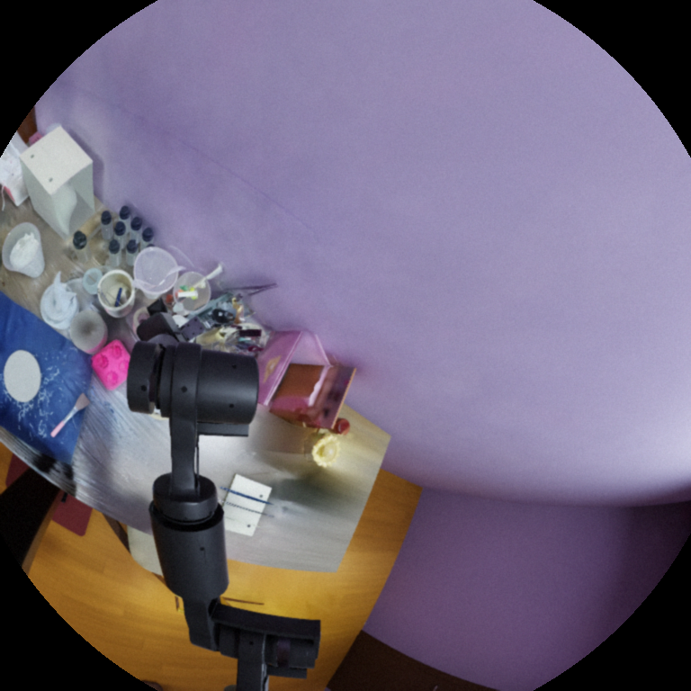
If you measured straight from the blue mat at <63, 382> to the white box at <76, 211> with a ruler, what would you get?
34.4cm.
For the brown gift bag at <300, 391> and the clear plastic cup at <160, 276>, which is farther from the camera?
The brown gift bag.
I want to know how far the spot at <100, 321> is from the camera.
36.2cm.
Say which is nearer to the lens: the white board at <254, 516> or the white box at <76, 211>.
The white box.
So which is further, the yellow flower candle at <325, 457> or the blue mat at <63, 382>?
The yellow flower candle.
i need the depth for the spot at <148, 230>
40.2cm.
